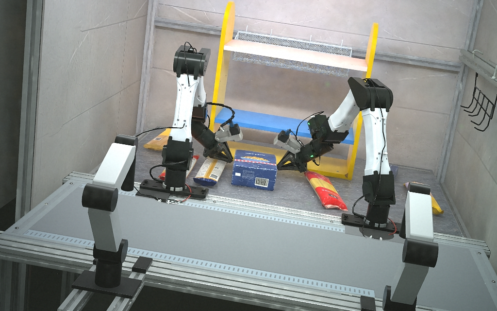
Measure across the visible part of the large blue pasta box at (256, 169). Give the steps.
Actual span ~ 14.0 cm
Edge pixels: (233, 166), (276, 173)
Span in pixels = sqrt((276 - 233)**2 + (173 - 166)**2) = 44 px
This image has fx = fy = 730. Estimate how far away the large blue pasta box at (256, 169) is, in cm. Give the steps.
Distance = focal length * actual span / span in pixels = 730 * 14.0 / 44 = 232.3 cm
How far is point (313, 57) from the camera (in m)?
2.537
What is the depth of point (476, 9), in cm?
267.6
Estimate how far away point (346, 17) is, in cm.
276.5
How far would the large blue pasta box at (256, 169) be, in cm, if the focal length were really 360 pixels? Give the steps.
Distance = focal length * actual span / span in pixels = 360 * 14.0 / 44 = 114.5 cm
